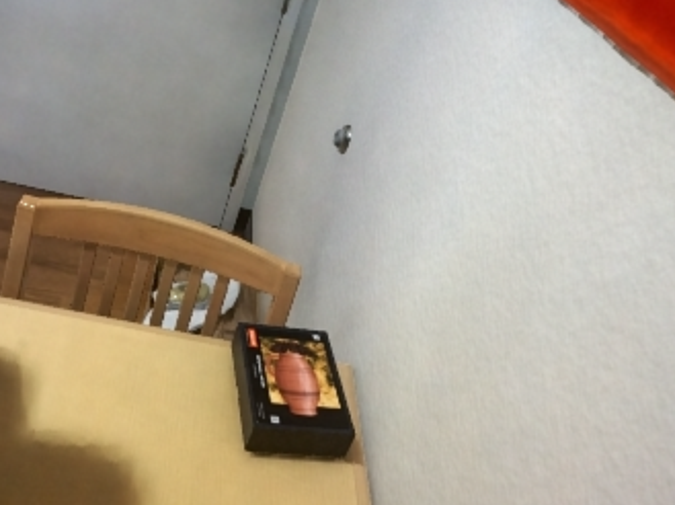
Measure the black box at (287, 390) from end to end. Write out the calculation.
Physical size ≈ 14.9 cm
Endpoints: (238, 390), (342, 390)
Apparent size = 342 − 238 = 104 px
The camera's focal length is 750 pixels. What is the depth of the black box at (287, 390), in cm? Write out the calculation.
Distance from the camera = focal length × physical size / apparent size = 750 × 14.9 / 104 = 107.5 cm
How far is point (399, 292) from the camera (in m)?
1.105
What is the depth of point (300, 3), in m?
2.355
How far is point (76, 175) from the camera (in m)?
2.657
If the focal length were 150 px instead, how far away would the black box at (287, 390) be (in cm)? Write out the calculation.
Distance from the camera = focal length × physical size / apparent size = 150 × 14.9 / 104 = 21.5 cm
